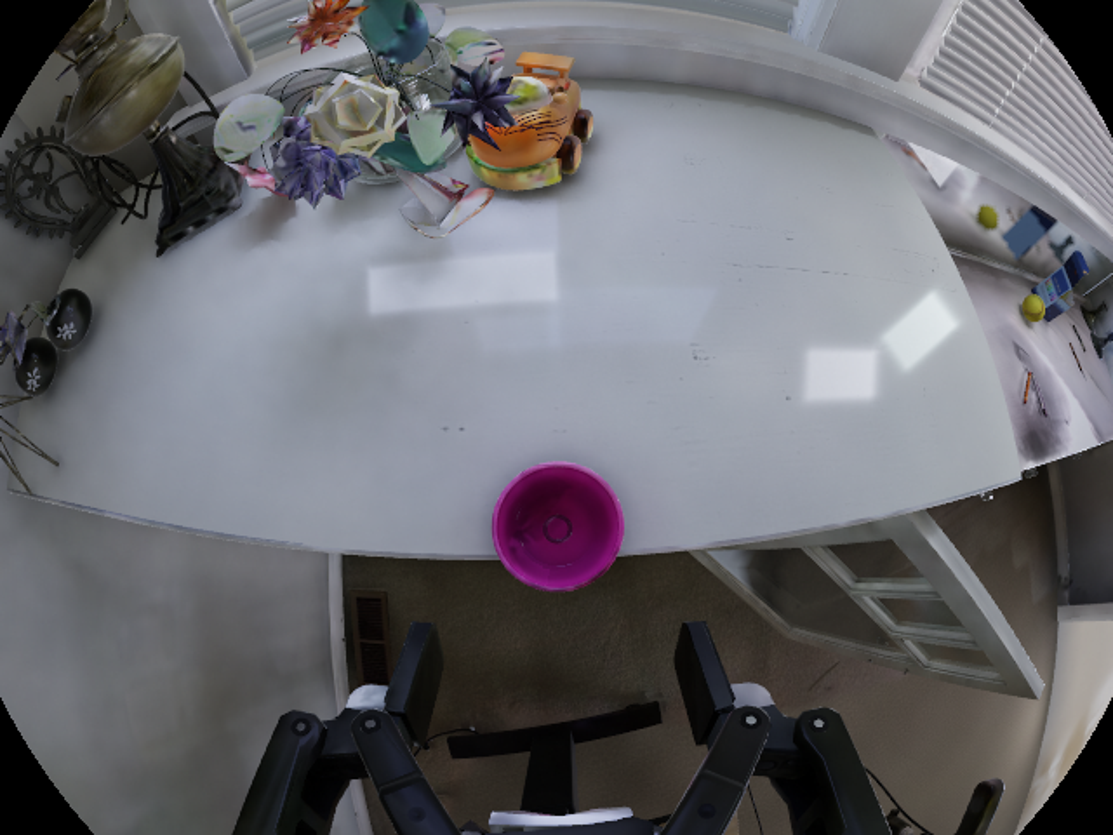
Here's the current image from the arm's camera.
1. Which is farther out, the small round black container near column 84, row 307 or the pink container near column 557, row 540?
the small round black container
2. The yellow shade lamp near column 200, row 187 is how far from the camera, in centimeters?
27.0 cm
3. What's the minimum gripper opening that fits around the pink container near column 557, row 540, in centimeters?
5.8 cm
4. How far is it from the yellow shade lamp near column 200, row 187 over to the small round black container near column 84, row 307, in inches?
7.8 in
